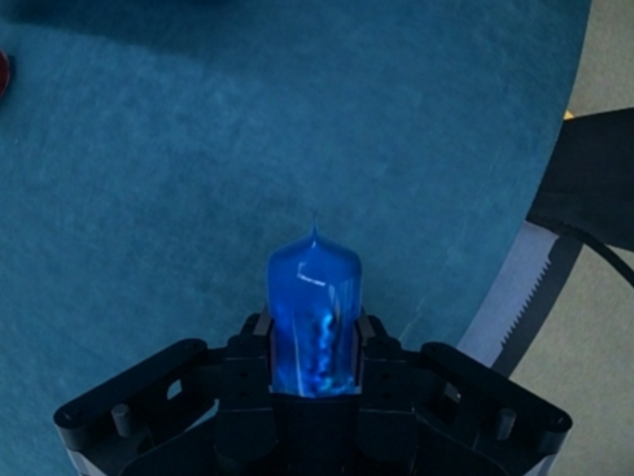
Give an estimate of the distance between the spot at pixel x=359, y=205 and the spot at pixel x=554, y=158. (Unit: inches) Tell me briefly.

Approximately 15.2 inches.

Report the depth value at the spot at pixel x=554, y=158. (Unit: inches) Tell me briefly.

Around 15.8 inches.

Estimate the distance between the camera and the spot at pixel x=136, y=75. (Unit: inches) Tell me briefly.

Estimated at 7.9 inches.

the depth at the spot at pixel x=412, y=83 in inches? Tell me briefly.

Close to 8.1 inches.

